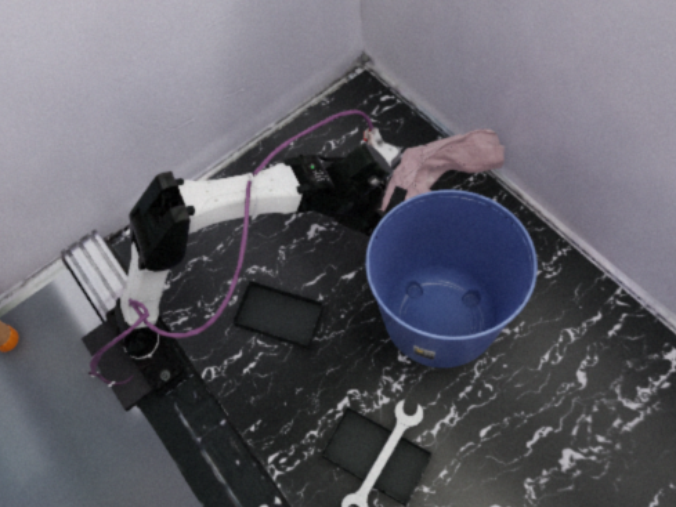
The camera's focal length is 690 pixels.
### How wide is the blue trash bin, in centimetres? Digits only.
27

### wondering how long the black flat box located at (293,322) is
Answer in centimetres. Digits only.
16

